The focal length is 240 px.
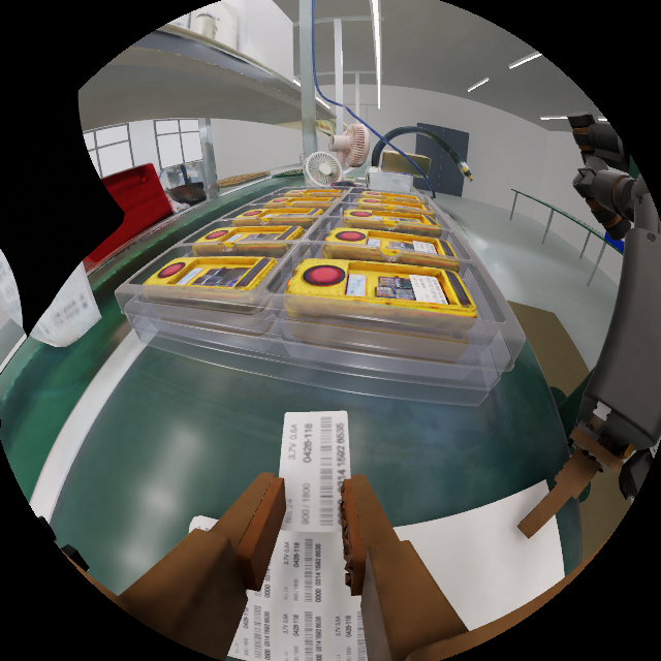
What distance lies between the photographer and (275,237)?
10.41 inches

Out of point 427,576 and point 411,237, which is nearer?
point 427,576

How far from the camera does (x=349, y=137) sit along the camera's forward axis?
0.654 metres

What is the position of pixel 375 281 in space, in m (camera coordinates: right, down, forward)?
(0.035, -0.038, 0.183)

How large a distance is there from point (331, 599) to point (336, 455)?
9.6 centimetres

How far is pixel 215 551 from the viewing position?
0.022m

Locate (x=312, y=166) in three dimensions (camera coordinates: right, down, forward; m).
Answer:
(-0.057, -0.512, 0.628)

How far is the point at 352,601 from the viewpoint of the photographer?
0.215 feet

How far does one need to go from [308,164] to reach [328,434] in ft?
2.550

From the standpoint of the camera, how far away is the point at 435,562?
7.8 cm

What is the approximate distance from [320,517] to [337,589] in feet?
0.255

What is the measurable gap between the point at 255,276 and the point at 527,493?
259mm

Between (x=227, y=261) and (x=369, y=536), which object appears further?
(x=227, y=261)

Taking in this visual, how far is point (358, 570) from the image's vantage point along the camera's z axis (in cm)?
2.5

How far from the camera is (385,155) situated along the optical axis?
1.969 ft

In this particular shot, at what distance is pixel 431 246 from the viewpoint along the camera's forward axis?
239 millimetres

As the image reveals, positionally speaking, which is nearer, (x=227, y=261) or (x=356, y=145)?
(x=227, y=261)
